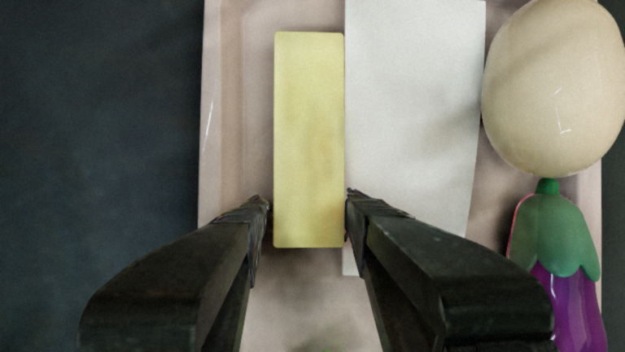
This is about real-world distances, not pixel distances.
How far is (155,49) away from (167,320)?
0.12m

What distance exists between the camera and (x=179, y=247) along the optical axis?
97 millimetres

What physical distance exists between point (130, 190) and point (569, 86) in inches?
6.00

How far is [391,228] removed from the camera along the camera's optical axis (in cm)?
10.7

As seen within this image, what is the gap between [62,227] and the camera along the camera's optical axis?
15.4 cm

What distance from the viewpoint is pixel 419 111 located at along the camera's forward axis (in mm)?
152

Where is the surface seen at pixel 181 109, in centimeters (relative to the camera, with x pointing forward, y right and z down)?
(15.8, -5.1, -2.5)

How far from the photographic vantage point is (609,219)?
170 millimetres

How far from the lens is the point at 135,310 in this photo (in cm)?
7.0

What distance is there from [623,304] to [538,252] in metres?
0.07

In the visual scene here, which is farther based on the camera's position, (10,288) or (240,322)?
(10,288)

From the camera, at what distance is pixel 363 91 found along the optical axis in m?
0.15

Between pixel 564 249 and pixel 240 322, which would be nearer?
pixel 240 322

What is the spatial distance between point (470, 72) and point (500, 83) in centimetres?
1.9

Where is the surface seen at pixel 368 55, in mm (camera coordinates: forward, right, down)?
(148, 20, -43)

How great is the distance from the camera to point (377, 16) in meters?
0.15

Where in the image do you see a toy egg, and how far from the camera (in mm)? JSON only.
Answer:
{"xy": [559, 79], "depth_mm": 122}
